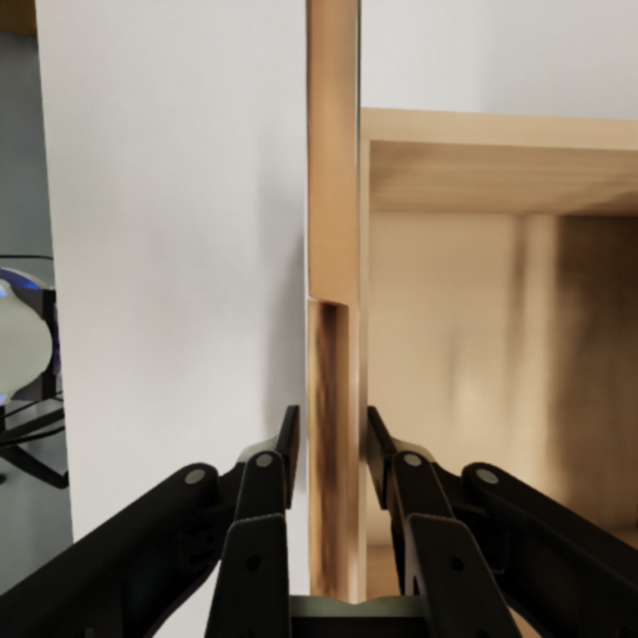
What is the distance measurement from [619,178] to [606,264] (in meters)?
0.09

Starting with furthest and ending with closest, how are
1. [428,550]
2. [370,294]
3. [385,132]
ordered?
[370,294] > [385,132] > [428,550]

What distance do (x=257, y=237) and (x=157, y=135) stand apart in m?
0.13

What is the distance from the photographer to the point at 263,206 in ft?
0.71

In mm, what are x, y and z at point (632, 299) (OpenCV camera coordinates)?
(252, -15, 172)

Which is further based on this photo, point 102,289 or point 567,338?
point 102,289

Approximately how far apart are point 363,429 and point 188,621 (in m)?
0.36

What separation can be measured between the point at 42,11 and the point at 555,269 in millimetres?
497

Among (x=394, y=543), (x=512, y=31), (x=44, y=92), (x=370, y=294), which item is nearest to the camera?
(x=394, y=543)

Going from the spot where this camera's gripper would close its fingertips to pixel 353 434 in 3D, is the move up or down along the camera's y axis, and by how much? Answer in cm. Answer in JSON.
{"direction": "up", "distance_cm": 2.2}

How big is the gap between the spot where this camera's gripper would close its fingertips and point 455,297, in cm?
13.1

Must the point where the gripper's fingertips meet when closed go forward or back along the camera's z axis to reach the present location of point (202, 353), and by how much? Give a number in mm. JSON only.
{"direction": "forward", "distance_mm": 109}

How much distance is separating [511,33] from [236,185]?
0.32 metres

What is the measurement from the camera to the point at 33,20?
2.746 ft

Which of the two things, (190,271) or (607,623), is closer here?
(607,623)

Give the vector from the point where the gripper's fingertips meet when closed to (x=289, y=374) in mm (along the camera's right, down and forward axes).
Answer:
(-37, 5, 115)

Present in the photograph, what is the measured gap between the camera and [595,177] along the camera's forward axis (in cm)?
11.6

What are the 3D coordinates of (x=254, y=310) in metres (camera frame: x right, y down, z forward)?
(-0.066, -0.008, 0.221)

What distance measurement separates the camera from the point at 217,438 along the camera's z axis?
227 mm

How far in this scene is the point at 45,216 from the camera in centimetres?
89.8

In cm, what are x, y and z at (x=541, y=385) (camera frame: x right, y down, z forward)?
(17.8, 5.3, 17.2)

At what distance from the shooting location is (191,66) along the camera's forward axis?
0.20 metres

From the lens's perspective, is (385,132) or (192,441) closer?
(385,132)

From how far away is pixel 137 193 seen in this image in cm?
20.8

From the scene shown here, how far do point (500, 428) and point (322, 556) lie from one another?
16.9 centimetres

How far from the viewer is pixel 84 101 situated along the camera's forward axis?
201 mm

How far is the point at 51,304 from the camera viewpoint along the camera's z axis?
328 mm
